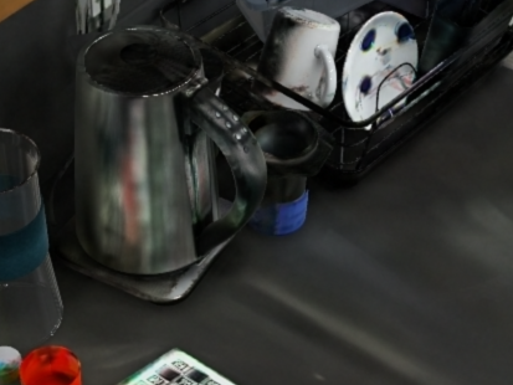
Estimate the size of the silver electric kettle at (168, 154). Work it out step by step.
Real span ~ 25.0 cm
Edges: (163, 27), (174, 273)
Span in pixels = sqrt((174 - 163)**2 + (273 - 27)**2) = 246 px
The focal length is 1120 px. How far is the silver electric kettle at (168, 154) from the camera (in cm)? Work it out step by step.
Distance = focal length * real span / span in pixels = 1120 * 25.0 / 246 = 113.8 cm
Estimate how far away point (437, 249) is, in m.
1.232
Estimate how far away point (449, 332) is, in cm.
114.7
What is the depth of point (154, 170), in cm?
107.0
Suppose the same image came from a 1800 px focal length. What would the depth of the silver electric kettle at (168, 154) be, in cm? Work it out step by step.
Distance = focal length * real span / span in pixels = 1800 * 25.0 / 246 = 182.9 cm
